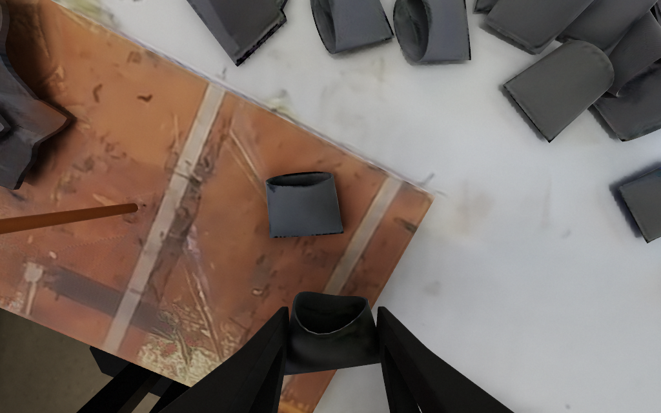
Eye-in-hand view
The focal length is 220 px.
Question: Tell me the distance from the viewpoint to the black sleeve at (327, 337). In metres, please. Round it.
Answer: The black sleeve at (327, 337) appears at a camera distance of 0.08 metres.

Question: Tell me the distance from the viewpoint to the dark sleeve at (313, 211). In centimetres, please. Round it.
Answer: The distance from the camera to the dark sleeve at (313, 211) is 11 centimetres.

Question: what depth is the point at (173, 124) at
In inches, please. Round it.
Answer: The distance between the lens and the point at (173, 124) is 5 inches.

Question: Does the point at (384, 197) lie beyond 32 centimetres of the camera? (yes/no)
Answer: No.

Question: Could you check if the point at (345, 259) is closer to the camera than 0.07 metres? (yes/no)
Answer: No.

